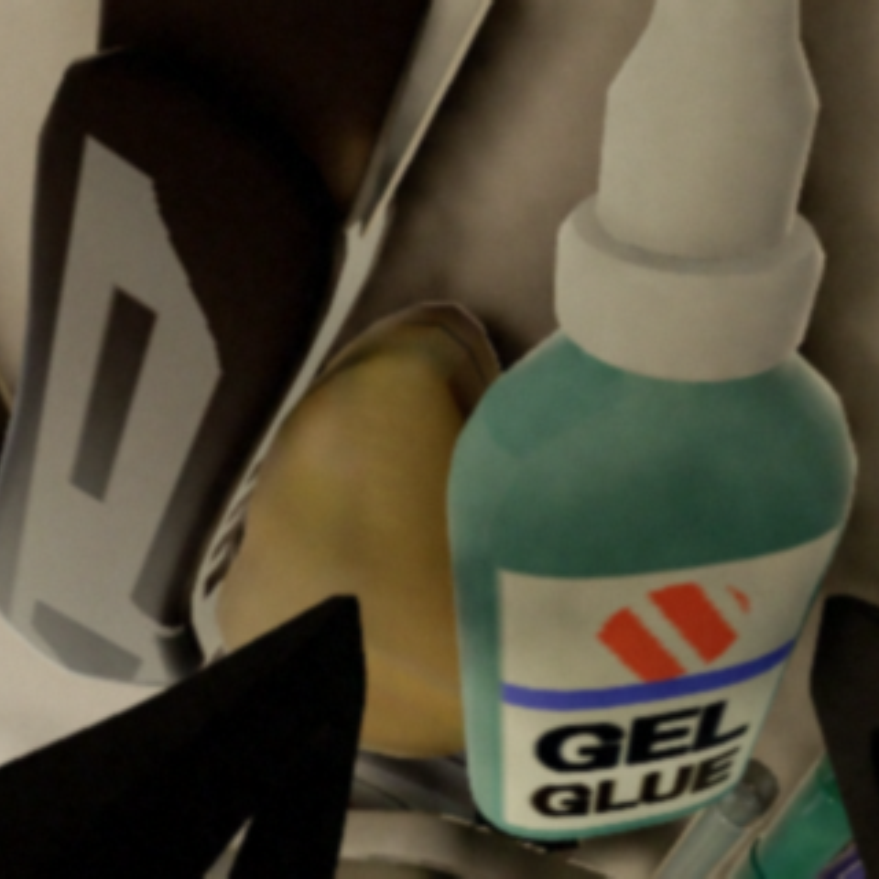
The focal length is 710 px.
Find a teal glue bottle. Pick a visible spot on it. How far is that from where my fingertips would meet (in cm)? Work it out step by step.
Where the fingertips would meet: at (589, 639), depth ≈ 8.5 cm
Teal glue bottle: at (655, 553), depth ≈ 6.3 cm
Ahead = object depth - fingertip depth = 6.3 - 8.5 = -2.2 cm
Right of the fingertips ≈ 0.4 cm
Down from the fingertips ≈ -1.4 cm
Distance = sqrt(ahead^2 + right^2 + down^2) = sqrt((-2.2)^2 + 0.4^2 + (-1.4)^2) = 2.6 cm
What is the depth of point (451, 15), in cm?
5.6
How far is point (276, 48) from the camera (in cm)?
5.8
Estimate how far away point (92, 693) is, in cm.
19.0
